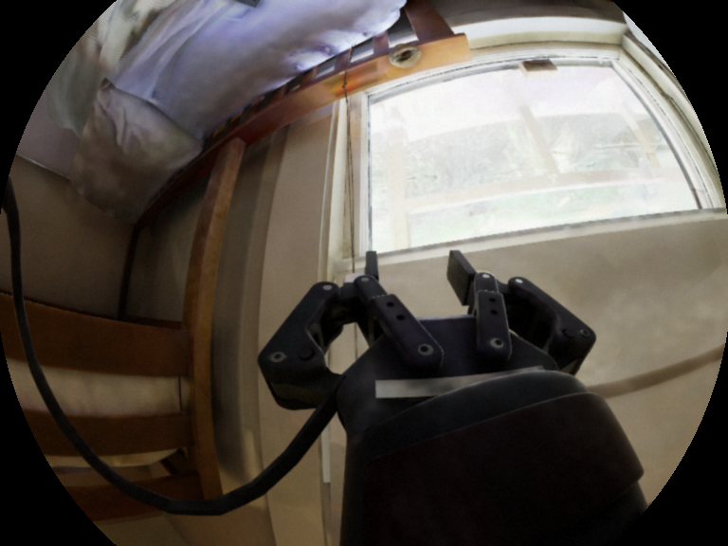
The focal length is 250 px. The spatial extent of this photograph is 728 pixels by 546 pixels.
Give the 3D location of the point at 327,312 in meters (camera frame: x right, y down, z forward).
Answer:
(-0.017, 0.019, 0.119)

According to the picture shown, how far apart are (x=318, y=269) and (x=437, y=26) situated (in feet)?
1.842

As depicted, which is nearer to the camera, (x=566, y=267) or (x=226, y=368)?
(x=566, y=267)

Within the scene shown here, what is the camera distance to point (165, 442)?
12.02 inches

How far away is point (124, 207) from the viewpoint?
0.619 meters

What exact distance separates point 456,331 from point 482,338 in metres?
0.015

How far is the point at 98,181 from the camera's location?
0.454m

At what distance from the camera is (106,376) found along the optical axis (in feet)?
0.836

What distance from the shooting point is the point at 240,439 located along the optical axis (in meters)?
0.452

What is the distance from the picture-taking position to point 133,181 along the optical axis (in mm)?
535

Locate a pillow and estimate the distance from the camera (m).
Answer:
(127,165), 0.474 m

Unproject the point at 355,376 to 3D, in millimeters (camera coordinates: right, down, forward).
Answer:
(-3, 33, 75)

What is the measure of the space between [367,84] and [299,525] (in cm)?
91.4

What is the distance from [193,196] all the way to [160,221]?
47.1 cm

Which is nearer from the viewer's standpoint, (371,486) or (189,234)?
(371,486)

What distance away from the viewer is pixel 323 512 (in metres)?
0.317

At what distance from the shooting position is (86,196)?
498 mm

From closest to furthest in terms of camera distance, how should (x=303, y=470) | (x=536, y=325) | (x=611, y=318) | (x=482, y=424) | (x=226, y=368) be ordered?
(x=482, y=424) < (x=536, y=325) < (x=611, y=318) < (x=303, y=470) < (x=226, y=368)
